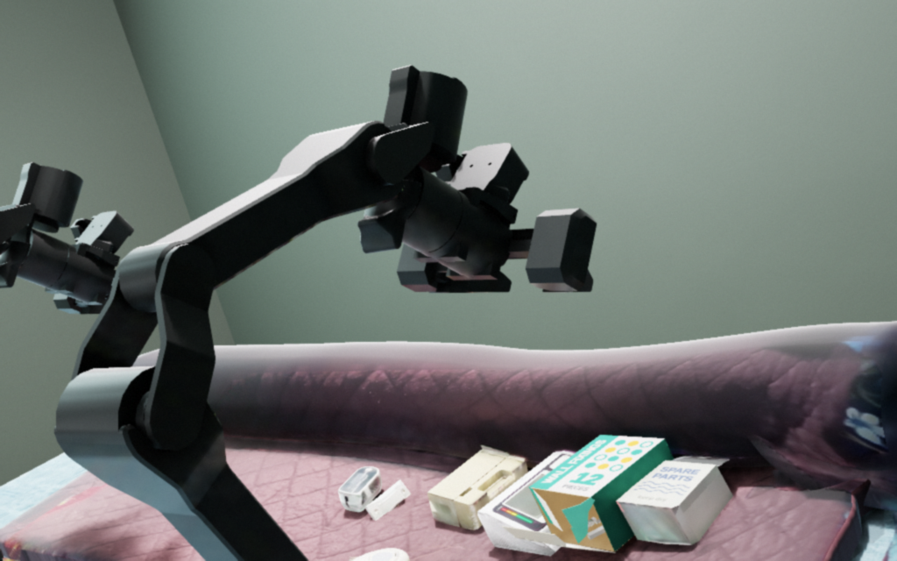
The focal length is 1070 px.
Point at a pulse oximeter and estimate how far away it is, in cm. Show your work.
Location: (352, 500)
Endpoints: (343, 506), (379, 470)
Size in pixels = sqrt((379 - 343)^2 + (506 - 470)^2) = 51 px
Physical size ≈ 5.9 cm
Distance = focal length * physical size / size in pixels = 1070 * 5.9 / 51 = 123.8 cm
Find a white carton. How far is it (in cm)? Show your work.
Location: (679, 502)
Endpoints: (636, 537), (719, 470)
Size in pixels = sqrt((719 - 636)^2 + (537 - 470)^2) = 107 px
Physical size ≈ 10.1 cm
Distance = focal length * physical size / size in pixels = 1070 * 10.1 / 107 = 101.0 cm
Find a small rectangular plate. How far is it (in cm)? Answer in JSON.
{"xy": [396, 491], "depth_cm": 124.9}
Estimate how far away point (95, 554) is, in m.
1.299
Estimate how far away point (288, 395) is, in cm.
145.1
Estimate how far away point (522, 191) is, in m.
2.409
